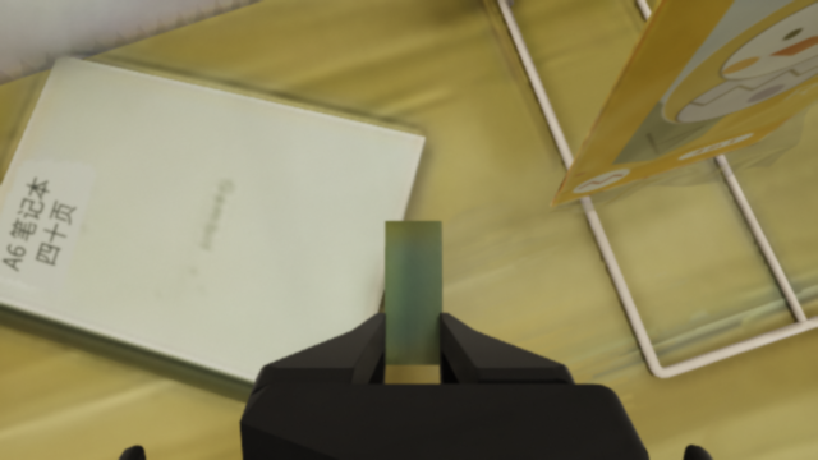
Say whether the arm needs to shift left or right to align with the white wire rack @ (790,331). Right
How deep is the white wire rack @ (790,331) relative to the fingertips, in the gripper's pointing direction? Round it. 0.05 meters
